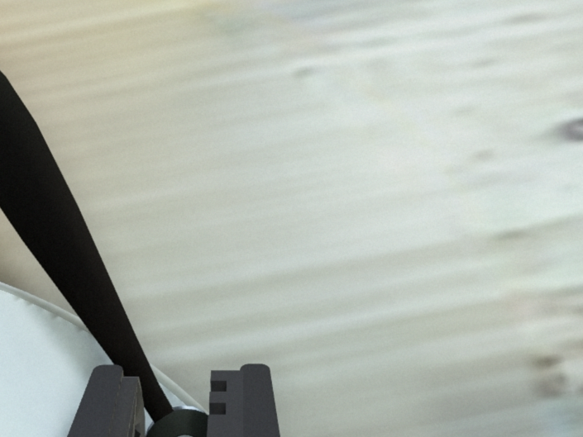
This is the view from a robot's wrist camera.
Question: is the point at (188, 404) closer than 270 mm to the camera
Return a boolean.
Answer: True

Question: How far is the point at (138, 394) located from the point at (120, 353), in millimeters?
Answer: 8

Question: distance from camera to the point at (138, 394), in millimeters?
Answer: 89

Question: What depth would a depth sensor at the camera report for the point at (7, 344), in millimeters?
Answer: 114

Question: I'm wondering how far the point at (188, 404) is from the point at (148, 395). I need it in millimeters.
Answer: 20

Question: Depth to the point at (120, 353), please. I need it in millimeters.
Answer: 95

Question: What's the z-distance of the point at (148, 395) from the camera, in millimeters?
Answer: 95

